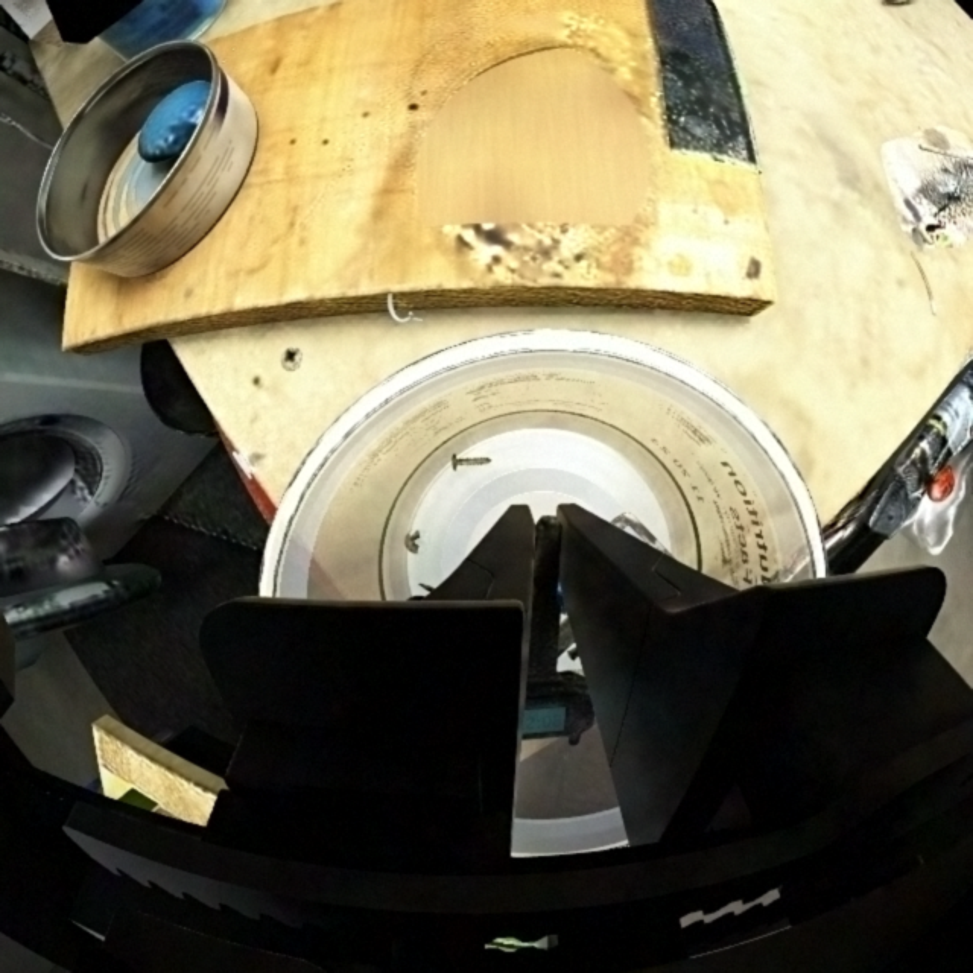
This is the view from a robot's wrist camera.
fingertips to the round open container at (227, 125) along approach axis: 5 cm
the round open container at (227, 125) left-right relation to gripper: left
